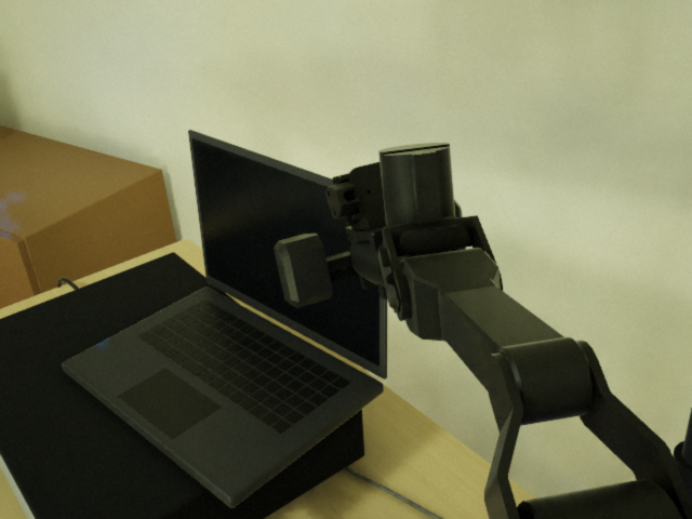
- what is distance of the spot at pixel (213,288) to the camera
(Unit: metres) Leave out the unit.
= 1.111
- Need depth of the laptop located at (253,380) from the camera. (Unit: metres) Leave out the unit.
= 0.901
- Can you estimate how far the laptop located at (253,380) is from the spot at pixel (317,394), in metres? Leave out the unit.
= 0.083
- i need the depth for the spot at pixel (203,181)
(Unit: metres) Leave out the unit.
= 0.998
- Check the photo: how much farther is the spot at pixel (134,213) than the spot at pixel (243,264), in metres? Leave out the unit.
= 1.005
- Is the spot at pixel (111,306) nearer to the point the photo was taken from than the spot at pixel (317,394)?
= no
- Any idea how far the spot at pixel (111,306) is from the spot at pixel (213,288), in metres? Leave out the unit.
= 0.145
